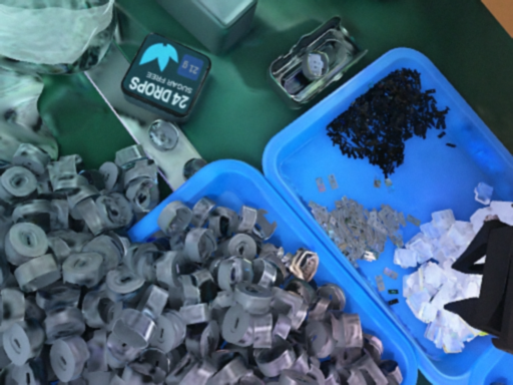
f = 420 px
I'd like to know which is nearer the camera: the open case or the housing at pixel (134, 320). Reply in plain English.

It's the housing.

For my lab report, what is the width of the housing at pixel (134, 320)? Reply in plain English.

27 millimeters or so.

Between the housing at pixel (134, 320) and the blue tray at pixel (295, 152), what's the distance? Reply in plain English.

About 220 millimeters.

